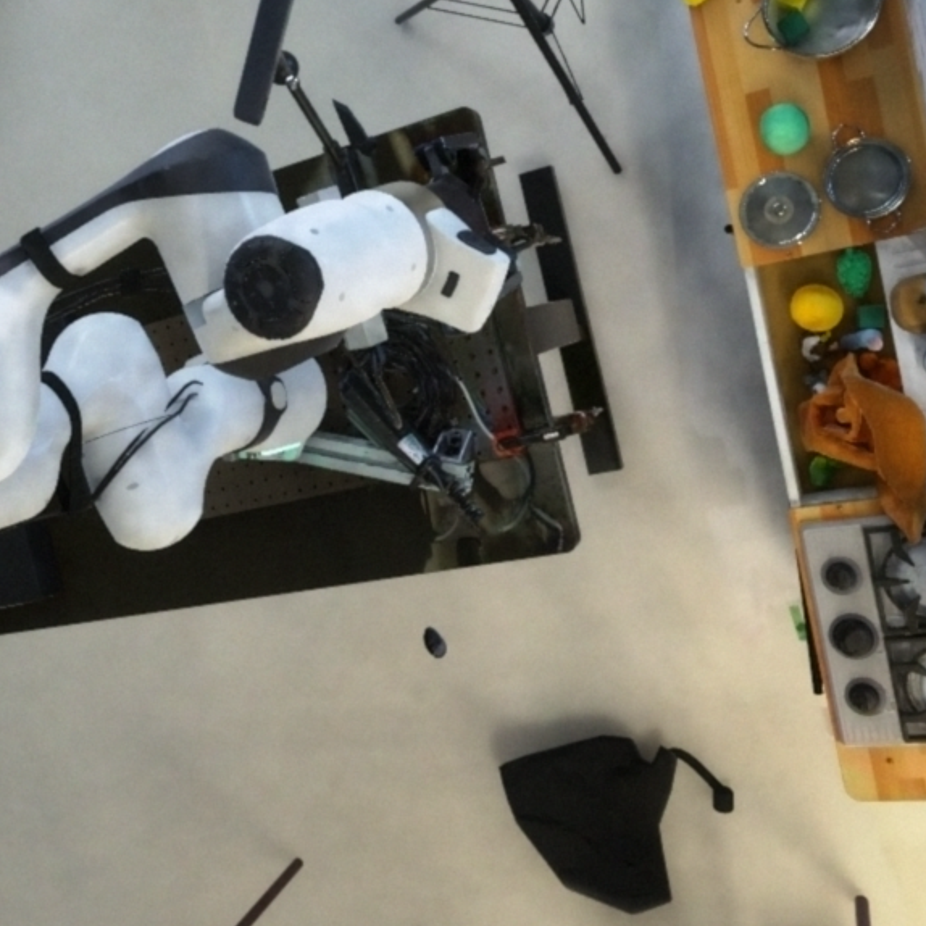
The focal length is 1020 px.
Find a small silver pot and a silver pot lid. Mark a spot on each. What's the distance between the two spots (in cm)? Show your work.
Small silver pot: at (854, 171), depth ≈ 128.8 cm
Silver pot lid: at (780, 210), depth ≈ 130.8 cm
Gap across the image ≈ 9.8 cm
Depth gap = 130.8 − 128.8 = 2.0 cm
Straight-line distance = √(gap across the image² + depth gap²) = √(9.8² + 2.0²) = 10.0 cm
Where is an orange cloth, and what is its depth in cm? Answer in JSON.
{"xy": [891, 450], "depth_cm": 125.1}
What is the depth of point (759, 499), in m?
1.91
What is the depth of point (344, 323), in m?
0.68
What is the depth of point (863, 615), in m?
1.31
